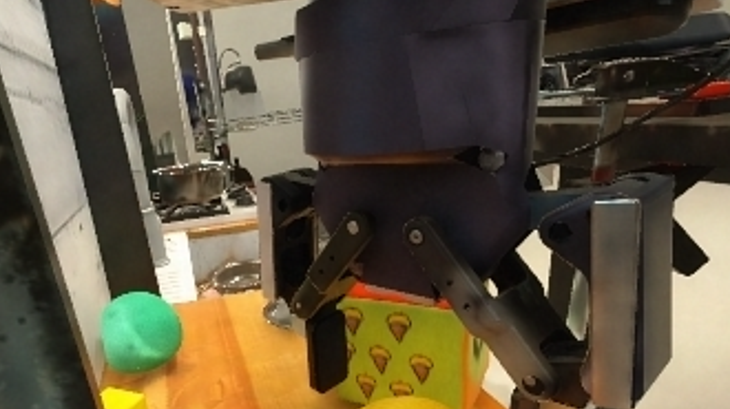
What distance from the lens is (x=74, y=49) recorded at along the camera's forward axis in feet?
1.294

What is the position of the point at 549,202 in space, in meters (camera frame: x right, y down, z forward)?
(0.048, 0.002, 0.160)

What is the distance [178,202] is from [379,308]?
2.105ft

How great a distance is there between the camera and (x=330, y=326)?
0.748 ft

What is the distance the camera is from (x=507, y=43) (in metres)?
0.154

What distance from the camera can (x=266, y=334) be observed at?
39.7 cm

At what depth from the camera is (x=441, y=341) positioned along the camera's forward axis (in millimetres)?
273

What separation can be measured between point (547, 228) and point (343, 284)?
0.089 m

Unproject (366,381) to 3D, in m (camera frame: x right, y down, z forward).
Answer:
(-0.003, 0.109, 0.295)

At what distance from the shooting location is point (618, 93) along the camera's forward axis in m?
0.455

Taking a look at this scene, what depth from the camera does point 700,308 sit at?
1.818 meters

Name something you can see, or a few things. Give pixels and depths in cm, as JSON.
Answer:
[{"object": "silver pot", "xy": [204, 189], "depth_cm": 83.2}, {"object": "green ball", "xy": [131, 332], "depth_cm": 31.1}]

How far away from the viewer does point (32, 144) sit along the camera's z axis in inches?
10.64

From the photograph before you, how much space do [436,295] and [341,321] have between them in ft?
0.227
